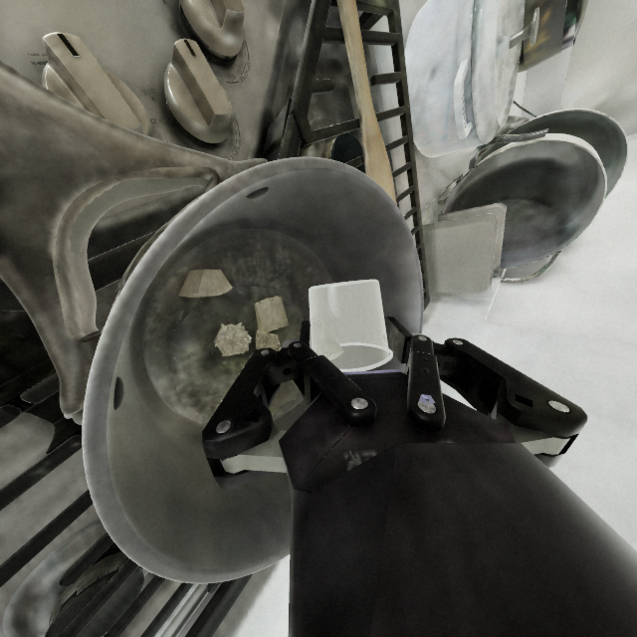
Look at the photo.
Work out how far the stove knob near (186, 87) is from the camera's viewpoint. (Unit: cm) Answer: 13.1 cm or so.
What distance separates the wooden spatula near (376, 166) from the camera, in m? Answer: I'd say 0.255 m.
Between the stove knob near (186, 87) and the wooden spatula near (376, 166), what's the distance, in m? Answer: Roughly 0.212 m in a straight line.
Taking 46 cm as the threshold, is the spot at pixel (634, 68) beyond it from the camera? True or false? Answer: true
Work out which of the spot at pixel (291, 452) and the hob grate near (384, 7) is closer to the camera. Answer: The spot at pixel (291, 452).
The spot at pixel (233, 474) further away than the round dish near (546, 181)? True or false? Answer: false
